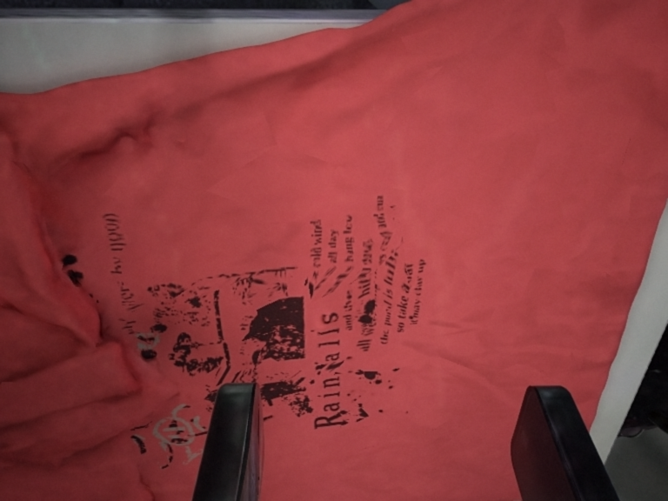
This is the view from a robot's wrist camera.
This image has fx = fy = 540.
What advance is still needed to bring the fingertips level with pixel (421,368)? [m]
0.184 m

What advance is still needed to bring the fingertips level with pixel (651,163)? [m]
0.206 m

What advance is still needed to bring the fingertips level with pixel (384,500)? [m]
0.175 m

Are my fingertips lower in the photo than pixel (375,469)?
no

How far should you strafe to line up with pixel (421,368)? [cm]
4.8 cm to the right

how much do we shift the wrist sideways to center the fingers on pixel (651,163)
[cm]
16.7 cm to the right

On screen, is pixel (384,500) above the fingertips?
no

